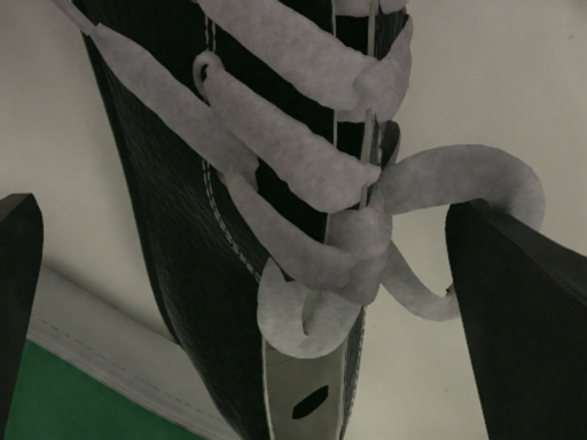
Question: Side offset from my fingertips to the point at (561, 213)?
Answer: Right by 10.4 centimetres.

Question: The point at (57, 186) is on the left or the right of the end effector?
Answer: Left.

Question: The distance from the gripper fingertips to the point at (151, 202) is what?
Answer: 3.7 centimetres.

